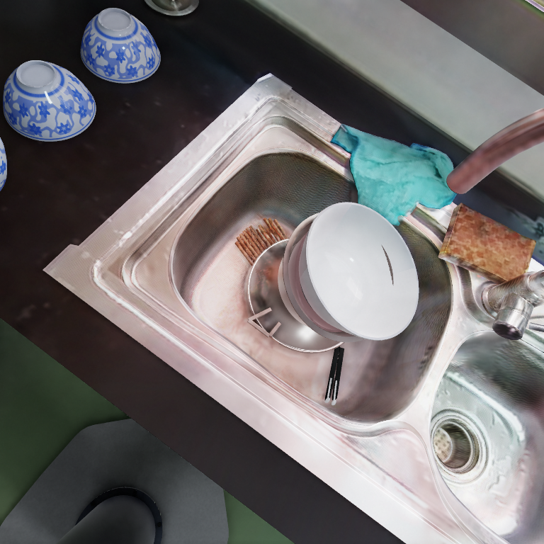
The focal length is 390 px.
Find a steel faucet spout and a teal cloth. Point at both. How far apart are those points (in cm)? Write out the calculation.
Steel faucet spout: at (505, 146), depth ≈ 28.8 cm
Teal cloth: at (375, 159), depth ≈ 59.1 cm
Difference across the image ≈ 8.0 cm
Depth difference = 59.1 − 28.8 = 30.3 cm
Total distance = √(difference across the image² + depth difference²) = √(8.0² + 30.3²) = 31.3 cm
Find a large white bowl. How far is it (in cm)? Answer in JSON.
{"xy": [334, 287], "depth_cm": 60.4}
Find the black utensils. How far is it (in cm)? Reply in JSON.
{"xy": [336, 392], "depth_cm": 63.4}
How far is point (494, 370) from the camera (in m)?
0.640
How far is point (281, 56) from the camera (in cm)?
65.0
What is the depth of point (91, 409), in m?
1.094
